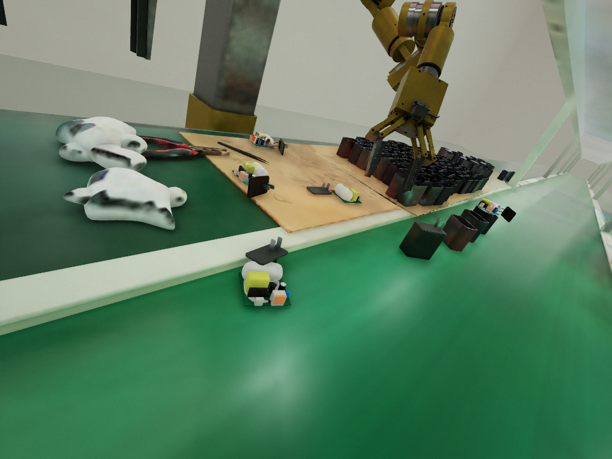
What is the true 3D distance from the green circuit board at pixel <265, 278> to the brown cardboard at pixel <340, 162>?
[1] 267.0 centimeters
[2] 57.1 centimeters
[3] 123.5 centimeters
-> [2]
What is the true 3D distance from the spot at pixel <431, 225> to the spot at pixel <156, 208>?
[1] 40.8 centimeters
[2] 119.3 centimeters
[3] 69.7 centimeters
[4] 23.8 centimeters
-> [1]
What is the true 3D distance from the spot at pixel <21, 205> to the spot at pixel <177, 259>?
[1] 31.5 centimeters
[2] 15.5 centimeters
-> [2]
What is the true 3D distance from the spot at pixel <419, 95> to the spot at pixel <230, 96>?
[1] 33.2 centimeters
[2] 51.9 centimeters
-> [2]
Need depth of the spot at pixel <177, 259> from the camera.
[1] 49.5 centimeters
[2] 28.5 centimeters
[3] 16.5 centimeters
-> [2]
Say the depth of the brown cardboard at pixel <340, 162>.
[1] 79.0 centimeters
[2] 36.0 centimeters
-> [1]
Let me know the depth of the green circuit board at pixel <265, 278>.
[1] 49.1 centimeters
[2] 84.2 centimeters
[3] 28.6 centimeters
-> [3]
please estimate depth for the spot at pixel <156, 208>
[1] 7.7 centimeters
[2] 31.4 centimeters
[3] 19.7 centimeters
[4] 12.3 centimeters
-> [2]
